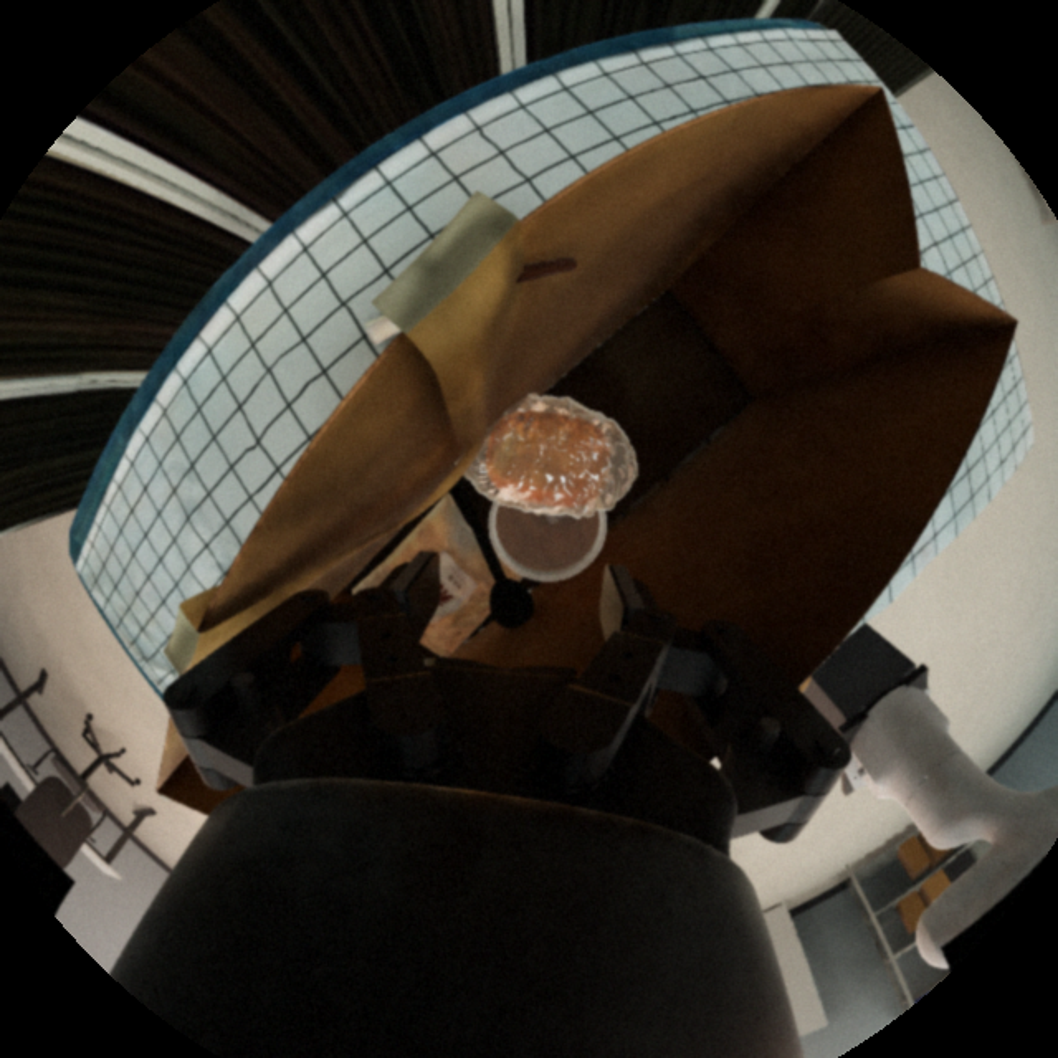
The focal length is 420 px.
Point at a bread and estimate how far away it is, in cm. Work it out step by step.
Position in the image: (564, 473)
Edges: (532, 511), (584, 406)
Size in pixels = √((584 - 532)² + (511 - 406)²) = 117 px
Actual size ≈ 7.2 cm
Depth = focal length × actual size / size in pixels = 420 × 7.2 / 117 = 25.8 cm
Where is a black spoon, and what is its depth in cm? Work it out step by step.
Position in the image: (503, 602)
Edges: (456, 494), (521, 624)
Size in pixels = √((521 - 456)² + (624 - 494)²) = 145 px
Actual size ≈ 11.6 cm
Depth = focal length × actual size / size in pixels = 420 × 11.6 / 145 = 33.6 cm
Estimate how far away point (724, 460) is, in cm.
26.0
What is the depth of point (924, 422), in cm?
9.5
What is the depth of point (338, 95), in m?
0.301
